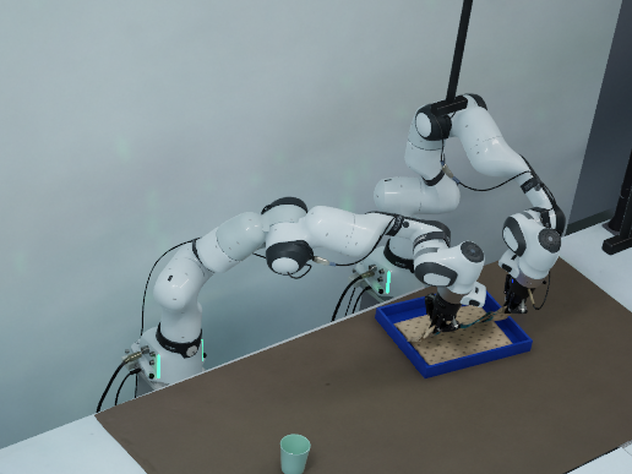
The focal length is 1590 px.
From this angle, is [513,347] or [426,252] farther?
[513,347]

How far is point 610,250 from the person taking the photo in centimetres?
338.3

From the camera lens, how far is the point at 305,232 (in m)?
4.05

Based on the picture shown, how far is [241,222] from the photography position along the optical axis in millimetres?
4066

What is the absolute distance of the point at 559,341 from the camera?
4.60 meters

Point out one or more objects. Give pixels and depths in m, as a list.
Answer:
- green cup [297, 446]: 4.042 m
- box [406, 311]: 4.630 m

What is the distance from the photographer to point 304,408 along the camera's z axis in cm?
424.1

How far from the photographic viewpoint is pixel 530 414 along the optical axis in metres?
4.32

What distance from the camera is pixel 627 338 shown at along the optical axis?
4.65m

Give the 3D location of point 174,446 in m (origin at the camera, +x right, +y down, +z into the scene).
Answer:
(-0.362, 0.537, 4.067)

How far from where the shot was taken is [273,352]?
4421 millimetres

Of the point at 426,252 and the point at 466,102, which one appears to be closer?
the point at 466,102

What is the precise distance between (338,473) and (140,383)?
747mm

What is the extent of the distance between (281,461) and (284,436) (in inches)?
5.15

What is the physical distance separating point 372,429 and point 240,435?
35.5 cm

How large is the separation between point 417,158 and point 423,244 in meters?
0.47

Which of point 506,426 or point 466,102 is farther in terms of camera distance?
point 506,426

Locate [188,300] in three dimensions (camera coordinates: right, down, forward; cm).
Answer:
(-33.6, 16.7, 417.5)
